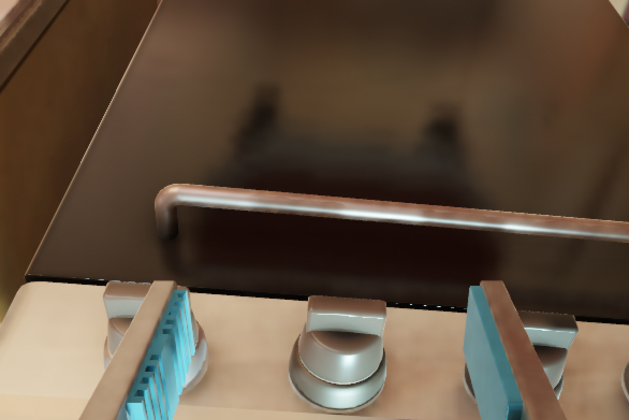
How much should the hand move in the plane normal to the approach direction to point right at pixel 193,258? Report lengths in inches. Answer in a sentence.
In the tool frame, pointing the fingers straight at pixel 193,258 calls for a shift of 3.5 inches to the left and 3.8 inches down.
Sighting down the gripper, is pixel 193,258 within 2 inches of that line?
Nope
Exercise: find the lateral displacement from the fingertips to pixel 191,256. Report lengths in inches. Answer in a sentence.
The side offset from the fingertips to pixel 191,256 works out to 3.6 inches to the left.
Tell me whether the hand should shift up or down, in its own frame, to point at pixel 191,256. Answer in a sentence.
For pointing at pixel 191,256, the required vertical shift in the gripper's own frame is down.
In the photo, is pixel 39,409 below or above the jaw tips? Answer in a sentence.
In the photo, pixel 39,409 is below the jaw tips.
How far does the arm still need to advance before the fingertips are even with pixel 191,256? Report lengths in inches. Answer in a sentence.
For the fingertips to be even with pixel 191,256, the arm must advance 8.3 inches.
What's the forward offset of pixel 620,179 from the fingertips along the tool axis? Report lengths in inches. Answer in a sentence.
Along the gripper's pointing direction, pixel 620,179 lies ahead of the fingertips by 13.4 inches.
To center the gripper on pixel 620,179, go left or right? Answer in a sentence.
With the gripper as reference, pixel 620,179 sits to the right.
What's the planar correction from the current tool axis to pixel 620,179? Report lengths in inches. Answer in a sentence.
To center pixel 620,179 on the tool axis, the gripper moves 8.9 inches to the right and 3.8 inches down.
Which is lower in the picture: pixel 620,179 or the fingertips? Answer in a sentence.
In the picture, the fingertips appear lower than pixel 620,179.
